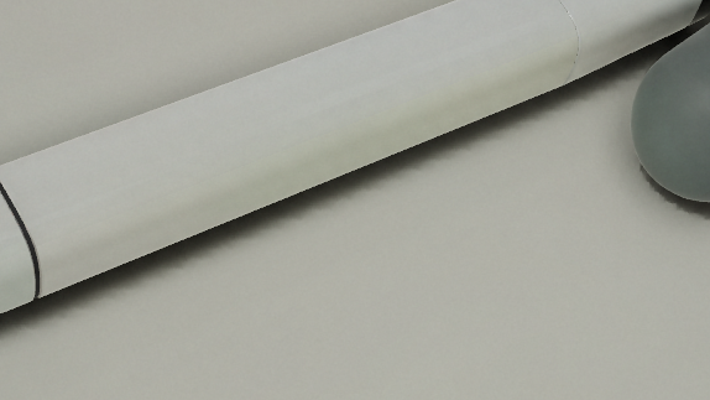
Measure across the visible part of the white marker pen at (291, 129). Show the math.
Actual span ≈ 1.7 cm
Edges: (268, 68), (313, 186)
Span in the image = √((313 - 268)² + (186 - 68)²) = 126 px
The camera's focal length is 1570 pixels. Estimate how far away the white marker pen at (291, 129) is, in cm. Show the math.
Distance = focal length × actual span / span in the image = 1570 × 1.7 / 126 = 21.2 cm
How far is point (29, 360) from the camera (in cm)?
19.9
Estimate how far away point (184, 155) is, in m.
0.201
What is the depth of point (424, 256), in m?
0.220
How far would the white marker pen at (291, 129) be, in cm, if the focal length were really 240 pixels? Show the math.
Distance = focal length × actual span / span in the image = 240 × 1.7 / 126 = 3.2 cm
